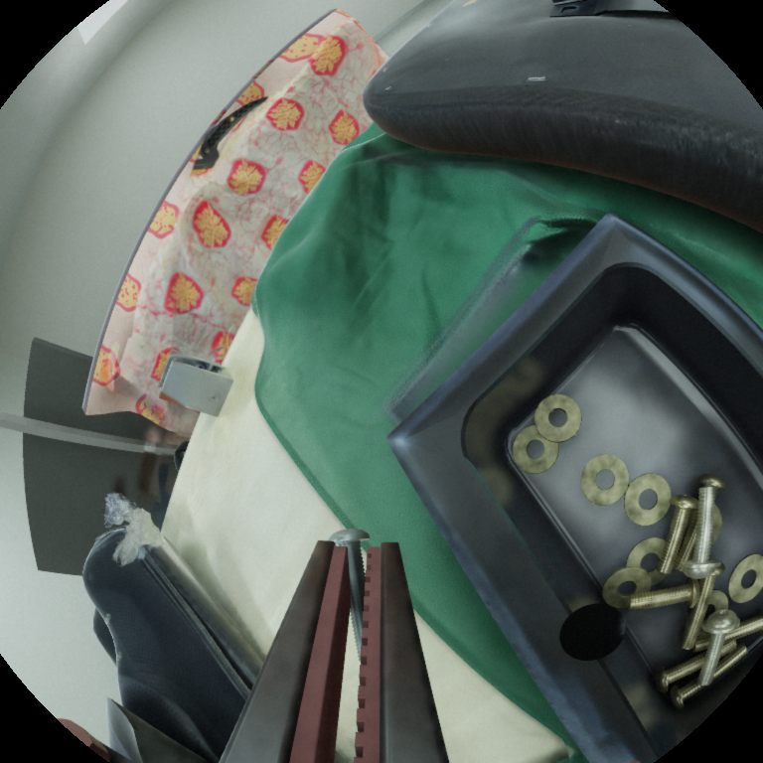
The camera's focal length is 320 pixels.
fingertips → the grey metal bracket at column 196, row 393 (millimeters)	248
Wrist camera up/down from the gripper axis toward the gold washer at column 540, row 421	up
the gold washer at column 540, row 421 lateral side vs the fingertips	right
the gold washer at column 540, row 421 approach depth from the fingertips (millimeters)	41
